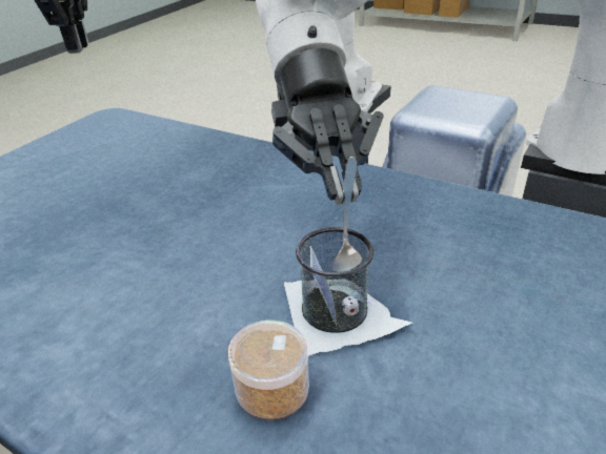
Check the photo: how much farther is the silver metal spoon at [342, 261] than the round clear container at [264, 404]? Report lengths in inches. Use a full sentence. From the camera, the silver metal spoon at [342, 261] is more distant than the round clear container at [264, 404] by 3.2 in.
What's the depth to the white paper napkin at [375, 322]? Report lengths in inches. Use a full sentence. The white paper napkin at [375, 322] is at a depth of 25.1 in.
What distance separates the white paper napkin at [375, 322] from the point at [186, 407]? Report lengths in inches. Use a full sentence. The estimated distance from the point at [186, 407] to the white paper napkin at [375, 322] is 9.5 in.
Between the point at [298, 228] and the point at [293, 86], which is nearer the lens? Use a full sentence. In this photo, of the point at [293, 86] and the point at [298, 228], the one closer to the camera is the point at [293, 86].
